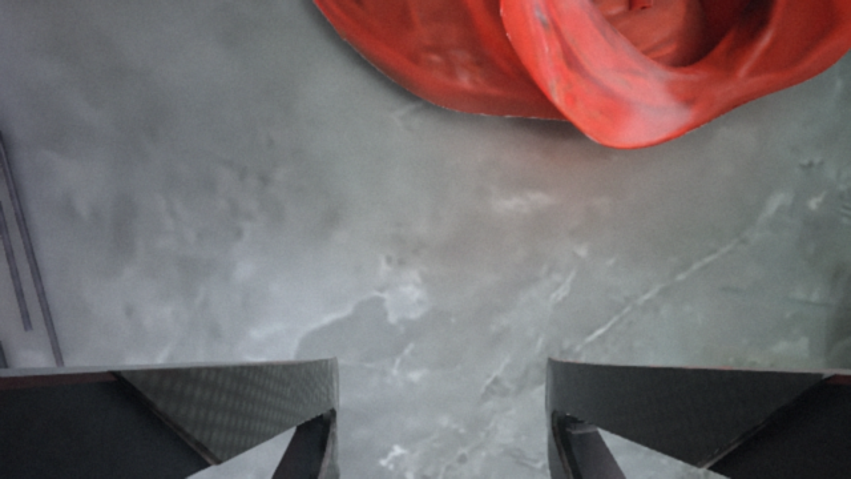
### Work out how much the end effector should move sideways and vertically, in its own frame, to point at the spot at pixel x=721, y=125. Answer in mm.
It's 150 millimetres right and 77 millimetres up in the gripper's frame.

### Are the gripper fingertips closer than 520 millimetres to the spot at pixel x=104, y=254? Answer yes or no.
yes

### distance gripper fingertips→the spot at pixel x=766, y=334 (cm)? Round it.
23 centimetres.

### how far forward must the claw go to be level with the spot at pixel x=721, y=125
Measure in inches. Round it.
About 5 inches along the axis.

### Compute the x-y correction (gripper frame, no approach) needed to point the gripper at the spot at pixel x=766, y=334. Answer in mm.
To line the gripper up with the spot at pixel x=766, y=334 in its own frame, it should move 183 millimetres right and 34 millimetres down.

